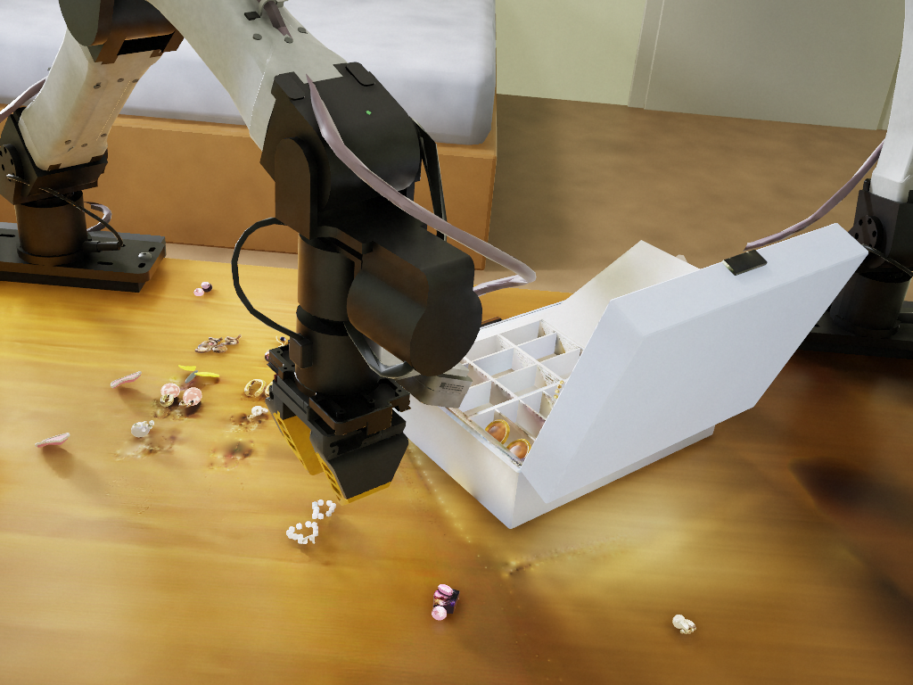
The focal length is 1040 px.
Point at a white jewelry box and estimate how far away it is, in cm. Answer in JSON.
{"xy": [686, 350], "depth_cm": 65.3}
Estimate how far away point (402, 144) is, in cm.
61.1
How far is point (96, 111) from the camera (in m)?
0.843
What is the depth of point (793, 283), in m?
0.678
